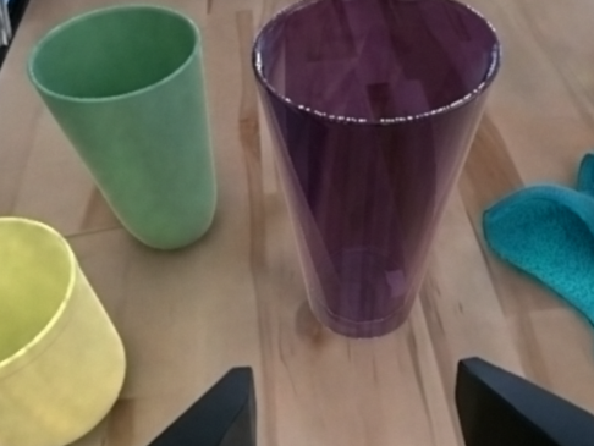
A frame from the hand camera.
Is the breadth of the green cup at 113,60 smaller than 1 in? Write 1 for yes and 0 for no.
0
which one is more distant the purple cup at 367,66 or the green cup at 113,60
green cup
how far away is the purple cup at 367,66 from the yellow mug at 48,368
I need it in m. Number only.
0.189
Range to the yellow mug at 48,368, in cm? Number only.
22.9
